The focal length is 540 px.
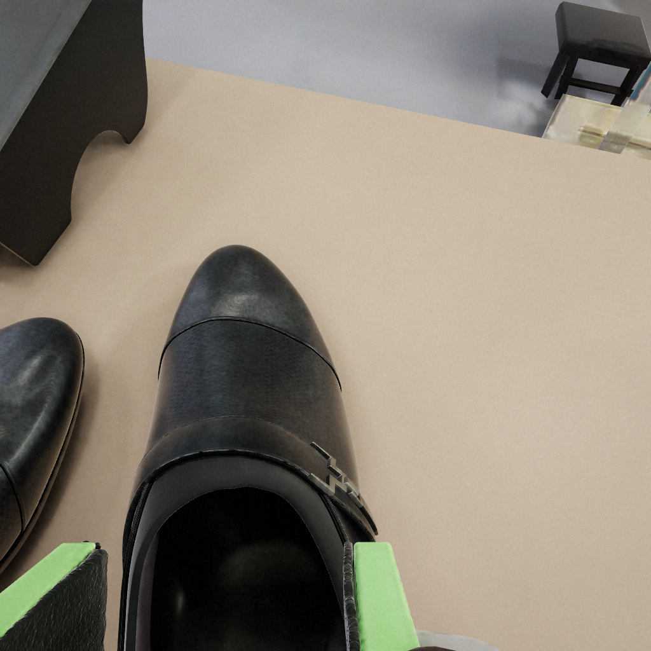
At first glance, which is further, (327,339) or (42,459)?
(327,339)

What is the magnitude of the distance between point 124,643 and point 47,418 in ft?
0.367

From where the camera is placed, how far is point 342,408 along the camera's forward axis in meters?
0.255

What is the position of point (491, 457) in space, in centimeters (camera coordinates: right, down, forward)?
(8.5, 6.8, 27.9)

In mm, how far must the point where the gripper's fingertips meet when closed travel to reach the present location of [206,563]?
118

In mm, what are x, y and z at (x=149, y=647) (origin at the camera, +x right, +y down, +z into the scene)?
(-58, 106, 178)

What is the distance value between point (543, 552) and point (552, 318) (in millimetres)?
143

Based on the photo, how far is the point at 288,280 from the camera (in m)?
0.289

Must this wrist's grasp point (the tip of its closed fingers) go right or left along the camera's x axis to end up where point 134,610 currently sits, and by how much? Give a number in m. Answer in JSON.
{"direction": "left", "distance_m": 0.033}

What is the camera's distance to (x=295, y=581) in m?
0.210

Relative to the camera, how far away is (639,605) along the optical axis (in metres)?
0.246

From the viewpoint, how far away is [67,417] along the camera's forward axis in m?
0.241

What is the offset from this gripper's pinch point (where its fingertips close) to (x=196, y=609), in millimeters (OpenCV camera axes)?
(-29, 52, 93)

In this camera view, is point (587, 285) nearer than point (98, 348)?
No

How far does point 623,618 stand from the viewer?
242mm

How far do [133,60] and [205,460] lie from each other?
0.302m

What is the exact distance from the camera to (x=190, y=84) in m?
0.433

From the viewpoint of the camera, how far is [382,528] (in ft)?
0.830

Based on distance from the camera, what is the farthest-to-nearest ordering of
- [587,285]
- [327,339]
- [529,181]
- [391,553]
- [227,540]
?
1. [529,181]
2. [587,285]
3. [327,339]
4. [227,540]
5. [391,553]

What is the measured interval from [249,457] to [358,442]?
0.116m

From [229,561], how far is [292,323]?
0.356ft

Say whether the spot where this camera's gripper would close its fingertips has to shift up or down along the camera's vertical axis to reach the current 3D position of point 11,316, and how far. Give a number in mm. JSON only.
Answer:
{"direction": "up", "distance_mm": 56}

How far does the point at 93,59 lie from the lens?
314 mm

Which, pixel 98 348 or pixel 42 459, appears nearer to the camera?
pixel 42 459

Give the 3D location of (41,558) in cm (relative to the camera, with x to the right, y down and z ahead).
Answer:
(-12.1, 9.9, 23.1)

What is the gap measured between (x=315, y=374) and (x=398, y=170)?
0.214 meters

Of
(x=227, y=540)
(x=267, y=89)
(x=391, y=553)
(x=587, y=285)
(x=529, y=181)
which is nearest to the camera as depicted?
(x=391, y=553)
